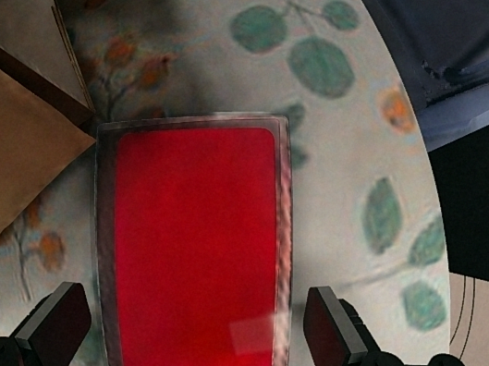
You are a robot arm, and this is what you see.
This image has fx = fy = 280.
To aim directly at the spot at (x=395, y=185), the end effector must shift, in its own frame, up.
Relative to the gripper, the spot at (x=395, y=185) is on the right.
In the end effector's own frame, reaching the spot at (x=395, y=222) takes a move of 88 millimetres right, 27 millimetres up and 14 millimetres forward.
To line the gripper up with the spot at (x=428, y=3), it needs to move 254 millimetres right.
